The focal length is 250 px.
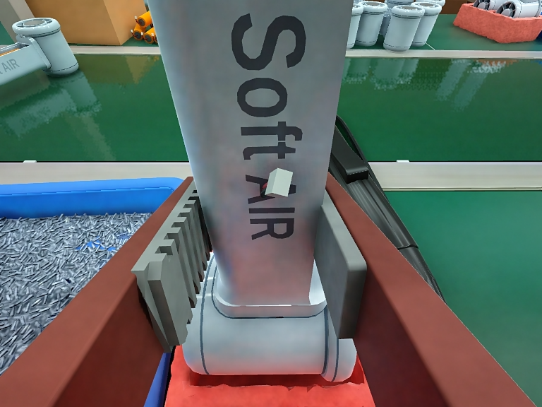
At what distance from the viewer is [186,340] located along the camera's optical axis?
9.0 centimetres

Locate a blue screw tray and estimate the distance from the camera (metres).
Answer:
(132, 190), 0.192 metres

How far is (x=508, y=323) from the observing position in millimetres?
159

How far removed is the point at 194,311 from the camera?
9.1 cm

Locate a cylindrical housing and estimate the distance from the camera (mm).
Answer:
(393, 30), 464 mm

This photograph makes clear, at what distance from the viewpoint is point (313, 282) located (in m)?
0.091

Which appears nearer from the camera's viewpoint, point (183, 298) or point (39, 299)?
point (183, 298)

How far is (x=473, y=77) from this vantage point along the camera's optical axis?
16.33 inches

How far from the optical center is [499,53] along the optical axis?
19.16 inches

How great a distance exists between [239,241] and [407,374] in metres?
0.045

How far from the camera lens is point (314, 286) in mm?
90

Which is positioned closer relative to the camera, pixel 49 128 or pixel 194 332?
pixel 194 332

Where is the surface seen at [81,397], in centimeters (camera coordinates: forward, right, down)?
(2.6, -2.0, 2.0)

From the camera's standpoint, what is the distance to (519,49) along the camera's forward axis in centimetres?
50.7

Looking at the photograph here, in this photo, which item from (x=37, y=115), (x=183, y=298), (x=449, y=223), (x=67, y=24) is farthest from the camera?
(x=67, y=24)

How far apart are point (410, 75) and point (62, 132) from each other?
1.671ft

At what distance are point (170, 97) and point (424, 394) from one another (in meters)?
0.398

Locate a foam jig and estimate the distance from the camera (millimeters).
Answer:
(508, 31), 516 millimeters

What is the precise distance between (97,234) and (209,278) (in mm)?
145

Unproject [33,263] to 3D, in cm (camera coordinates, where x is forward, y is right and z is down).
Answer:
(17.0, -16.3, 4.1)
